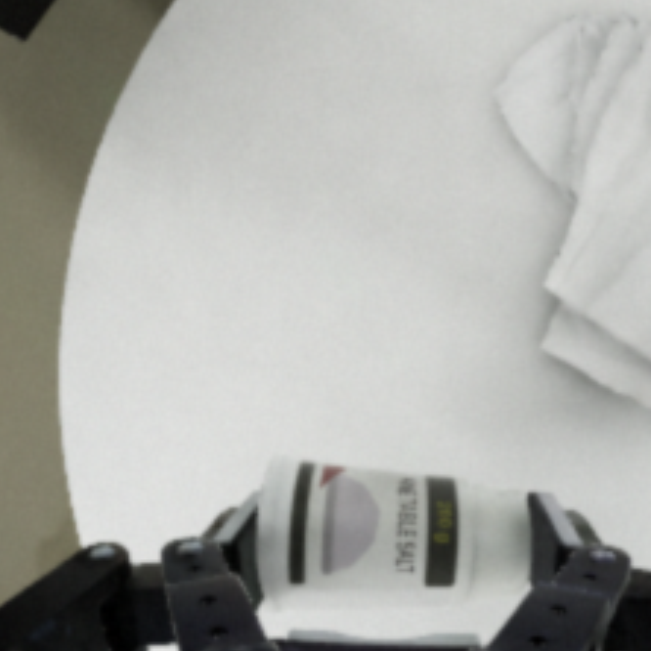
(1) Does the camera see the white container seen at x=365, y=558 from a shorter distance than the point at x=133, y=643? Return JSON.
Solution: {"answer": false}
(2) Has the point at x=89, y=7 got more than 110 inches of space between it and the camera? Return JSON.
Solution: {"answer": false}
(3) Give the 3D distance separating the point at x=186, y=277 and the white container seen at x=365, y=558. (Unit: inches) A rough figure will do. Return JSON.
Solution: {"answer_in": 7}
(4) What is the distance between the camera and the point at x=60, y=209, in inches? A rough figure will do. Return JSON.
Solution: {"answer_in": 46}
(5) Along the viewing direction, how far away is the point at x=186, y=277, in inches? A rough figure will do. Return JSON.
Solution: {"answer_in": 10}
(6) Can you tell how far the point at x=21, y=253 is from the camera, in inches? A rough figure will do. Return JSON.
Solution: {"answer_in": 47}
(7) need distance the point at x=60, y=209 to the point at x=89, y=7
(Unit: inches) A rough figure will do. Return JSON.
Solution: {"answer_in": 19}
